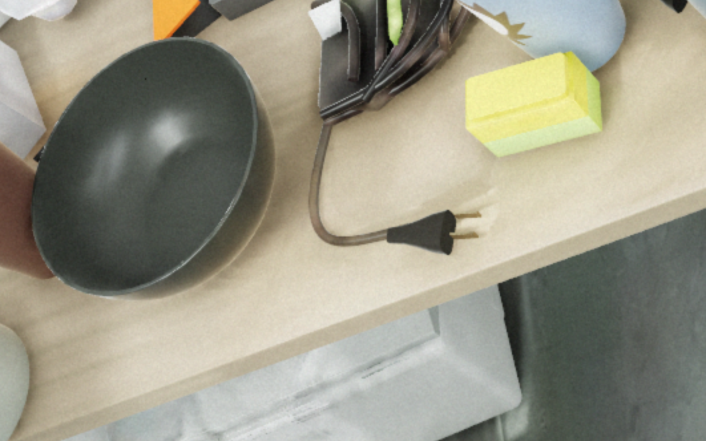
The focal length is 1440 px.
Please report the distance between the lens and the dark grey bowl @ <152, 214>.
0.940 m

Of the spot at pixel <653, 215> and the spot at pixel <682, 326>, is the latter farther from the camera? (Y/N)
Y

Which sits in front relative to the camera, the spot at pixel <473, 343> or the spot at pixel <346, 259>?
The spot at pixel <346, 259>

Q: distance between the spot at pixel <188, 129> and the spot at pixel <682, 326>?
0.739 m

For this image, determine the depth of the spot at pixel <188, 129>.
0.946 m

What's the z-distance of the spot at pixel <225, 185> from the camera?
0.916 m

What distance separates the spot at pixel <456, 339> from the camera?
1.453 m

